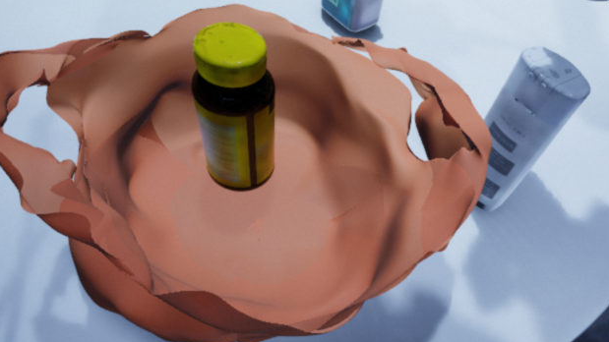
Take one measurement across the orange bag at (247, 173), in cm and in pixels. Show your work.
True span ≈ 22.1 cm
Edges: (38, 216), (486, 125)
Apparent span = √((486 − 38)² + (216 − 125)²) = 457 px
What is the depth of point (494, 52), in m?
0.46
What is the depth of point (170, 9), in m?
0.42
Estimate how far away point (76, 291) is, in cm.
26.4
